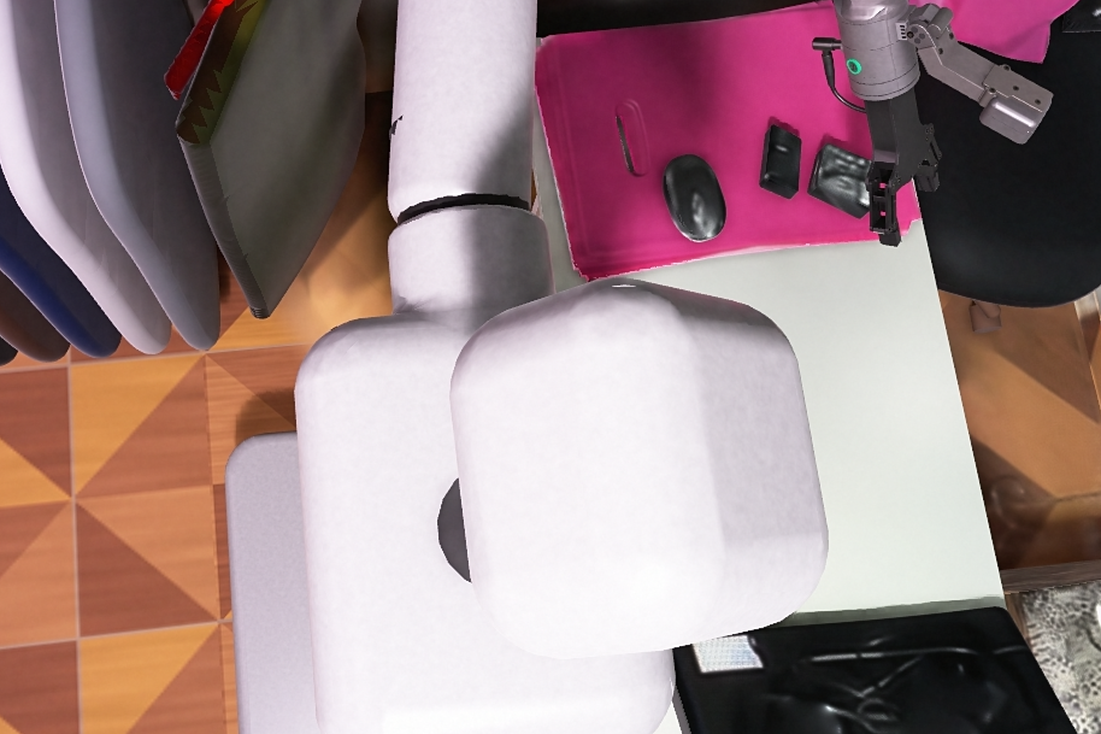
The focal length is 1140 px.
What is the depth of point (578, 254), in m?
1.191
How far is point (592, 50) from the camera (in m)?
1.240
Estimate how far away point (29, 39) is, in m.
1.079
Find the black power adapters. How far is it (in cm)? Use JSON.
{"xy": [826, 182], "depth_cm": 120.5}
